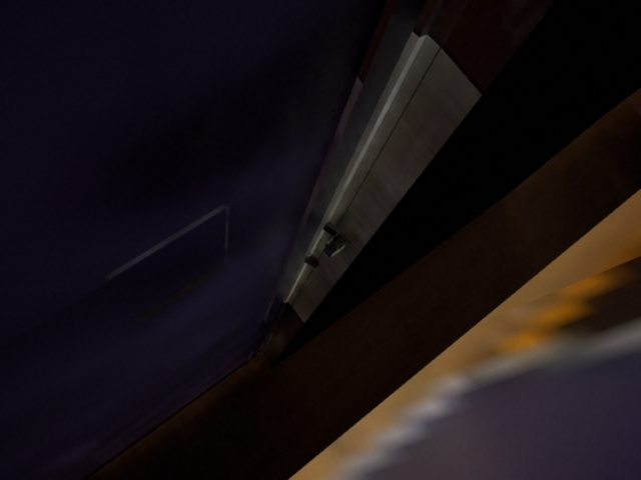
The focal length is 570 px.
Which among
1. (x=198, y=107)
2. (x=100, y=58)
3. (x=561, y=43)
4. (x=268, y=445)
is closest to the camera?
(x=100, y=58)

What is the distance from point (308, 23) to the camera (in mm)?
210

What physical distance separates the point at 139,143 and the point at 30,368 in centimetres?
21.3

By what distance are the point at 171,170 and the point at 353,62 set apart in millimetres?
98

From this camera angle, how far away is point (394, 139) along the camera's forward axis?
15.21 inches

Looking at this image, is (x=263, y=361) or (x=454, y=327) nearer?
(x=263, y=361)

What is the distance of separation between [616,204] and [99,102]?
1991mm

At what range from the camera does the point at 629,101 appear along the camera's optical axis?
2014mm

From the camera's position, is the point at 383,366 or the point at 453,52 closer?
the point at 453,52

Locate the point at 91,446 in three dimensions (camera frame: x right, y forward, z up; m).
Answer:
(-0.354, 0.882, -0.320)

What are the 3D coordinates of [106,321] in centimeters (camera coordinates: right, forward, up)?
(-13.7, 36.6, -5.2)

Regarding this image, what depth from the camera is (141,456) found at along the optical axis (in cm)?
140.8

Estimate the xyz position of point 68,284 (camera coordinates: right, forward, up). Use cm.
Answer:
(-12.1, 27.4, -2.1)

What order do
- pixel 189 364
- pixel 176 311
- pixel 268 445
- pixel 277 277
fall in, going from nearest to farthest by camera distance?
pixel 176 311 → pixel 277 277 → pixel 189 364 → pixel 268 445

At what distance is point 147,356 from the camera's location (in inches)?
21.84

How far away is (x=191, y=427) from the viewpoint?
144.7 cm

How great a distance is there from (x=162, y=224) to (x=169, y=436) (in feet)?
4.223

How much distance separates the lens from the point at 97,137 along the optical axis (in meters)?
0.185

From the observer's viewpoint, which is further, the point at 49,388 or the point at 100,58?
the point at 49,388

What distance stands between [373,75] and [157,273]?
0.174 metres

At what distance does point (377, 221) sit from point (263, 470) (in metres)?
1.151

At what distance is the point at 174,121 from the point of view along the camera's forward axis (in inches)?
8.17

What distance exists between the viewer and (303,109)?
27.7cm
